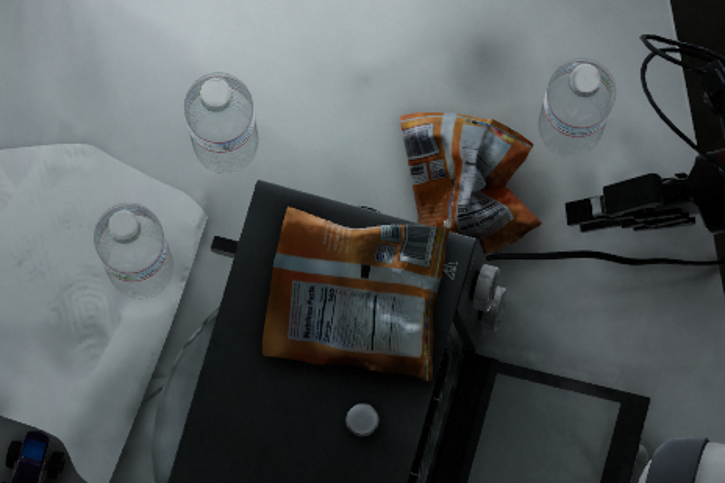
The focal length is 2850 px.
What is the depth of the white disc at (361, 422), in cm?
250.5
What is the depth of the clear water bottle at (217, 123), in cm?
259.5
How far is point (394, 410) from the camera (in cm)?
247.6
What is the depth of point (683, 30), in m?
3.525
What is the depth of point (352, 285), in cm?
245.7
